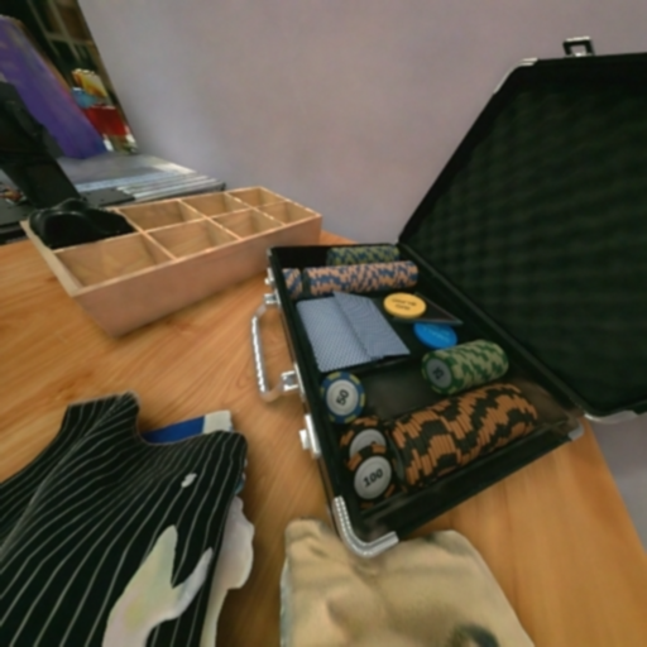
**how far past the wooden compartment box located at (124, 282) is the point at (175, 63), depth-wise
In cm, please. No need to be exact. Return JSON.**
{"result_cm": 24}

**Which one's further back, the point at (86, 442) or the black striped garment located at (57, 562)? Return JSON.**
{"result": "point at (86, 442)"}

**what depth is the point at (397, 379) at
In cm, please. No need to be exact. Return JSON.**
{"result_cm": 20}

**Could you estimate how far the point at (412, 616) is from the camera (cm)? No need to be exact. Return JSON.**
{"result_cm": 9}

